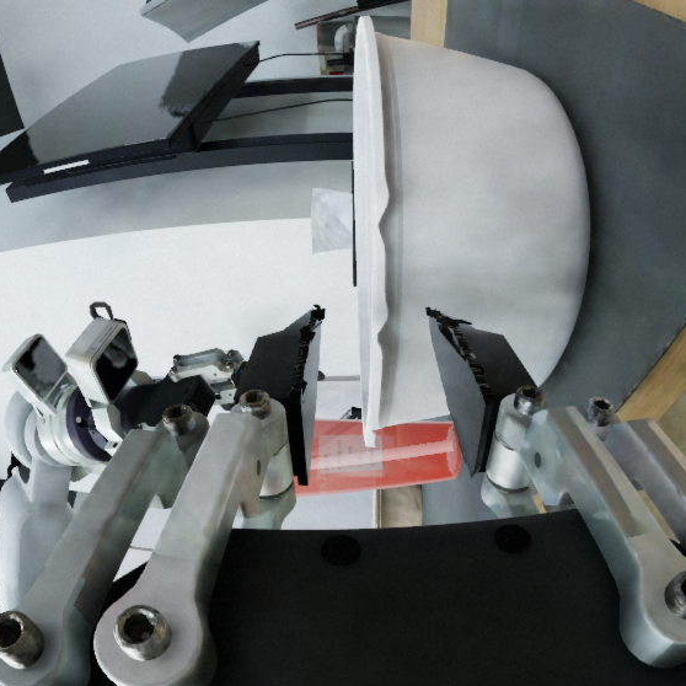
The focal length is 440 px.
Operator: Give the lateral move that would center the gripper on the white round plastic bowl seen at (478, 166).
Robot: From here, 1.5 inches right.
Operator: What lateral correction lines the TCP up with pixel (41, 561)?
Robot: My estimate is 11.7 inches left.
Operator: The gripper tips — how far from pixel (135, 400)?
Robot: It's 8.6 inches.
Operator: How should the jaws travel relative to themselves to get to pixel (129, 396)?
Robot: The move is 6.4 inches left, 4.2 inches down and 4.3 inches forward.
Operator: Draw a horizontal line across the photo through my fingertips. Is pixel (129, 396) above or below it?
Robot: Pixel (129, 396) appears below the fingertips in the photo.
